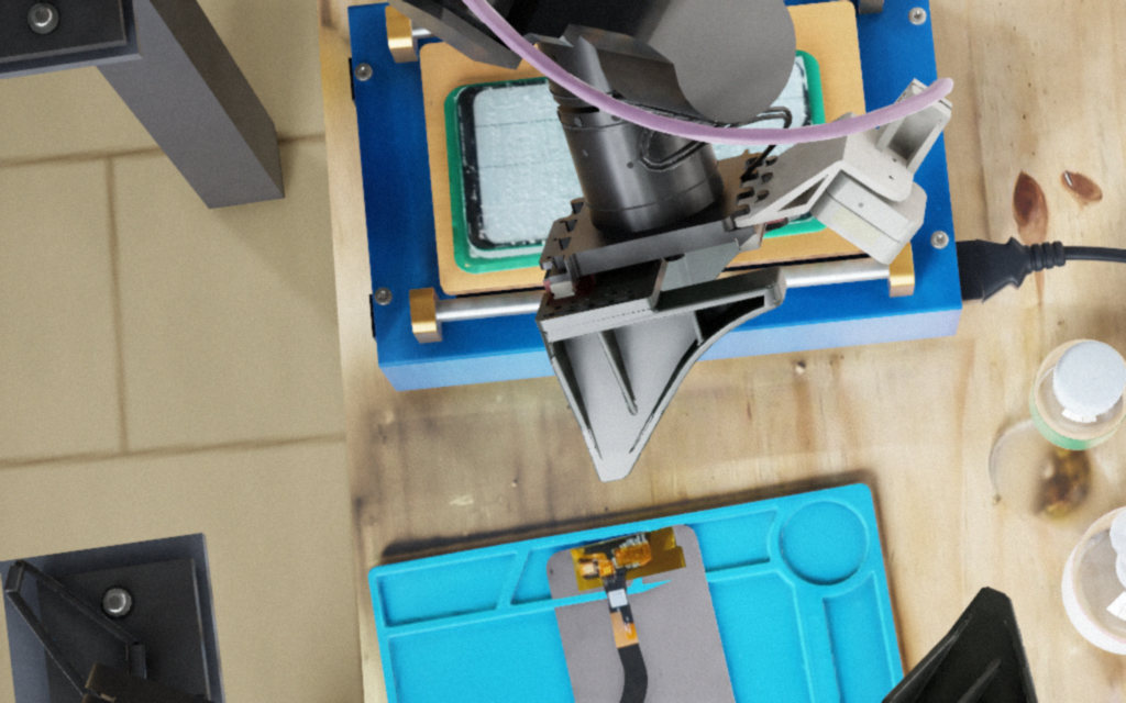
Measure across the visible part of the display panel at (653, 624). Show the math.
True span ≈ 7.2 cm
Endpoints: (563, 645), (713, 611)
Span in pixels = √((713 − 563)² + (645 − 611)²) = 154 px
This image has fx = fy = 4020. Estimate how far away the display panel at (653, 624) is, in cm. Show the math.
Depth = focal length × true span ÷ span in pixels = 4020 × 7.2 ÷ 154 = 187.9 cm
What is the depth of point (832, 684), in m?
1.867
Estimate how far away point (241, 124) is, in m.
2.544
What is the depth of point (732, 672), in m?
1.873
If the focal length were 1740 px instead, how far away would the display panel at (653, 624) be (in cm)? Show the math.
Depth = focal length × true span ÷ span in pixels = 1740 × 7.2 ÷ 154 = 81.4 cm
